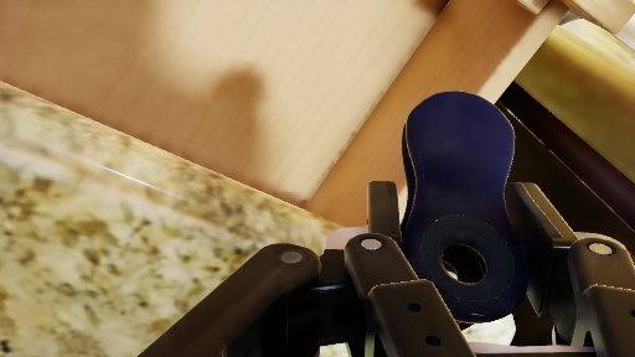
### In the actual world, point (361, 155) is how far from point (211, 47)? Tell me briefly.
Best guess: 11.9 centimetres.

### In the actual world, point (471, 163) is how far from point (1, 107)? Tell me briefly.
Best guess: 15.1 centimetres.

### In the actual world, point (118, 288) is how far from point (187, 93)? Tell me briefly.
Best guess: 17.0 centimetres.

